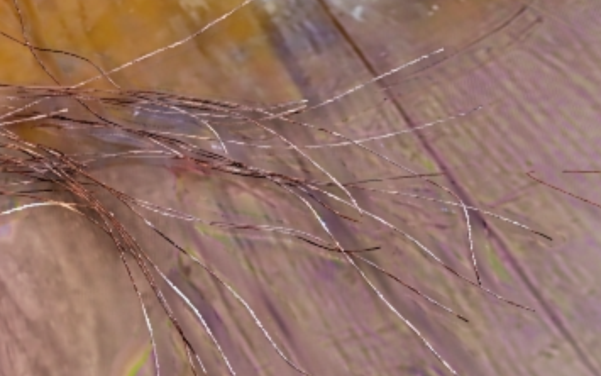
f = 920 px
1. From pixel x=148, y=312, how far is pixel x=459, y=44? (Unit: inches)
My estimate is 6.8 in.
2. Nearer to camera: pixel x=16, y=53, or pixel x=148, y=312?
Pixel x=148, y=312 is closer.
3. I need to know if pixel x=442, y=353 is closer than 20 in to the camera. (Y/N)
Y
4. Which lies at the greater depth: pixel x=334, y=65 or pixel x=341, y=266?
Farther: pixel x=334, y=65
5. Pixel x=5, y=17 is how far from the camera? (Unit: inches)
Around 16.3 in.
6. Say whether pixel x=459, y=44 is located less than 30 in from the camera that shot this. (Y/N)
Y
